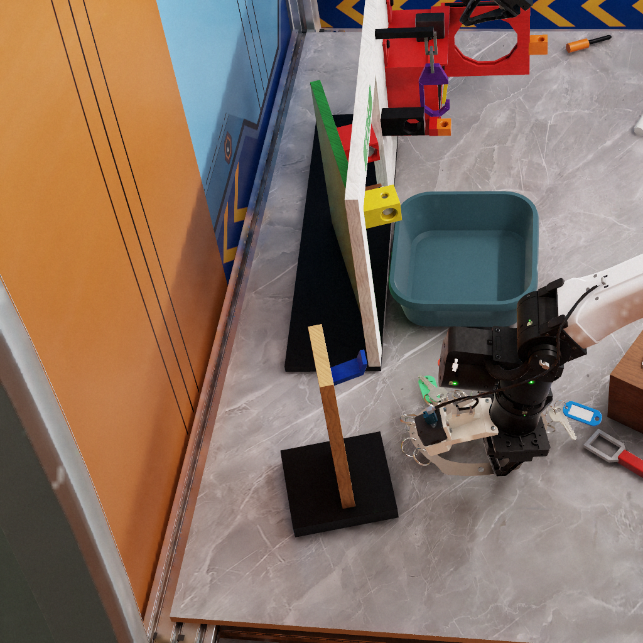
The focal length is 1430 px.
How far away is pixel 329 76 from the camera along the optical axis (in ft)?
7.63

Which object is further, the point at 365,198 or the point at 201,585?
the point at 365,198

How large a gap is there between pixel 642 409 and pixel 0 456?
0.83 metres

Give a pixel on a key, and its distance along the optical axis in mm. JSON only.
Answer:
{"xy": [581, 417], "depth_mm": 1772}

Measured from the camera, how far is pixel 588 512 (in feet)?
5.70

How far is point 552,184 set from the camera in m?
2.11

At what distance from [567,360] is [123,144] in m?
0.55

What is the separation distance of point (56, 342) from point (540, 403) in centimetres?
54.7

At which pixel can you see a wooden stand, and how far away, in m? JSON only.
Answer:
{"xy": [324, 503], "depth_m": 1.764}

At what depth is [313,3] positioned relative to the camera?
7.944 ft

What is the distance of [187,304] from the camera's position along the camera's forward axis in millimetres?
1904

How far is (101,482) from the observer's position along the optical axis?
5.221 ft

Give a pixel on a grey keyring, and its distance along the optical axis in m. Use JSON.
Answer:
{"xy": [458, 468], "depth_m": 1.744}

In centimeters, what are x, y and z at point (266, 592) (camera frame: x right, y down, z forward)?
(-6.6, 32.5, 171.7)

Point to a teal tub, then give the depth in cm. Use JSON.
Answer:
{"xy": [470, 245], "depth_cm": 204.2}

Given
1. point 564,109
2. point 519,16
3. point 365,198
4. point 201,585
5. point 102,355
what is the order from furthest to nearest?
point 564,109 → point 519,16 → point 365,198 → point 201,585 → point 102,355

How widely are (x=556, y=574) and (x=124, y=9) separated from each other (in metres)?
0.82

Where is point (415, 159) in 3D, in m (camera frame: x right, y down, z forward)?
(0.143, -0.247, 2.176)

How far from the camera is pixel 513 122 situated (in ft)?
7.23

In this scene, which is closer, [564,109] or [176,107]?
[176,107]

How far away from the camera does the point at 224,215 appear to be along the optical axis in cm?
207.5
